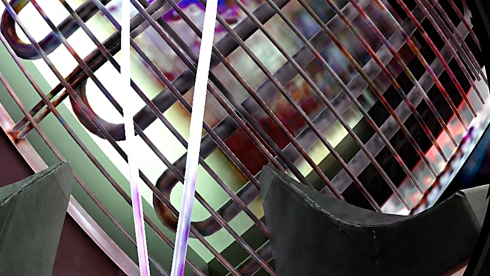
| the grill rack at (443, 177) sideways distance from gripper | right 0.20 metres |
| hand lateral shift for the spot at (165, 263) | left 0.01 metres |
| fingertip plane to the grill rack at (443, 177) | 0.02 metres |
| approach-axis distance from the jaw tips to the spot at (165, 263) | 0.01 metres |
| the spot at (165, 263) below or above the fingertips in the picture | below |
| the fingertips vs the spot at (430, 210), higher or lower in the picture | higher |
